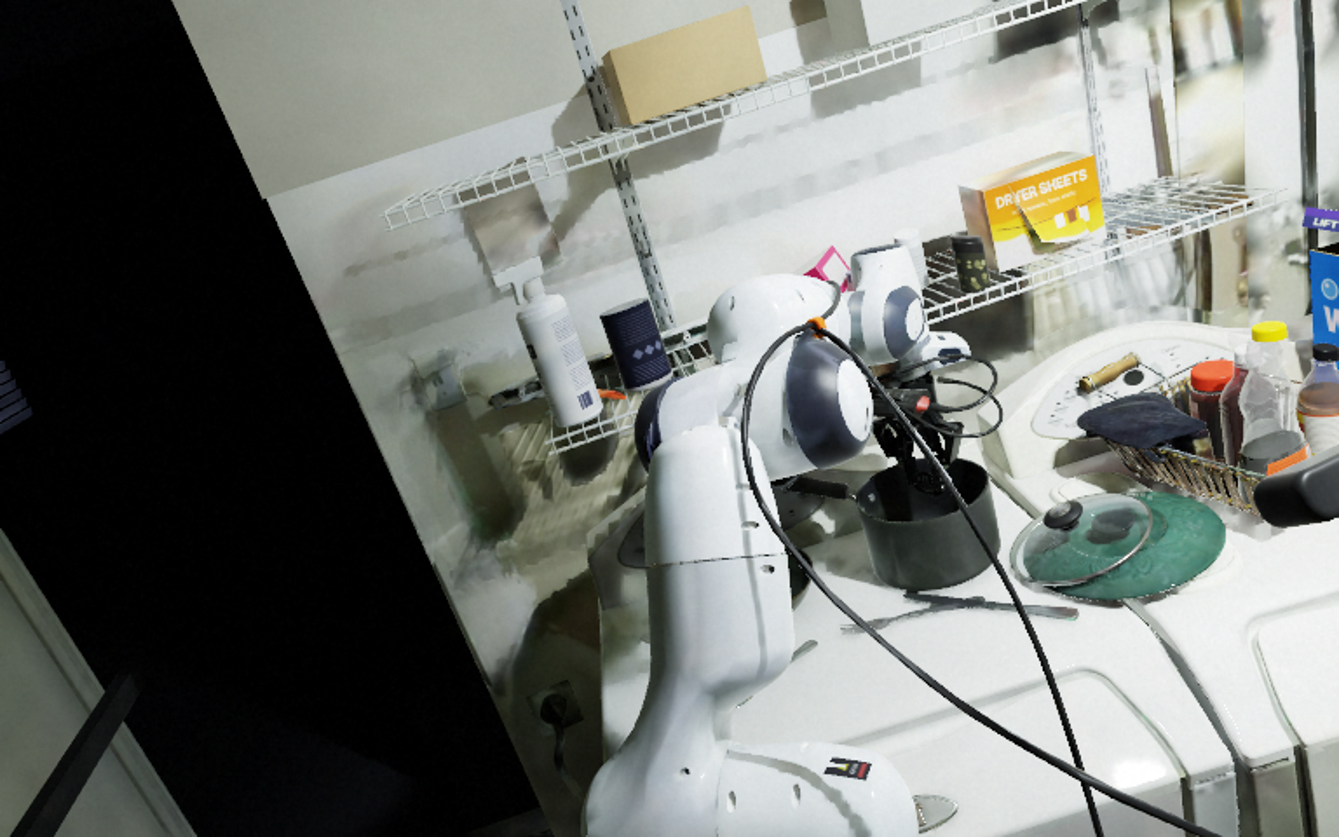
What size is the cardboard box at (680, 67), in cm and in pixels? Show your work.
Real size: about 23.7 cm
Endpoints: (612, 90), (758, 42)
Size in the image = sqrt((758 - 612)^2 + (90 - 42)^2) = 154 px
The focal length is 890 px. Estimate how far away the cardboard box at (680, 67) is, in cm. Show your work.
Depth = focal length * real size / size in the image = 890 * 23.7 / 154 = 137.0 cm
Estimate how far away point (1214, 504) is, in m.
1.223
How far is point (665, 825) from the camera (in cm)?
63.9
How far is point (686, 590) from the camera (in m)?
0.655
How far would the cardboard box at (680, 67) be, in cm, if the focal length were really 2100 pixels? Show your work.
Depth = focal length * real size / size in the image = 2100 * 23.7 / 154 = 323.2 cm
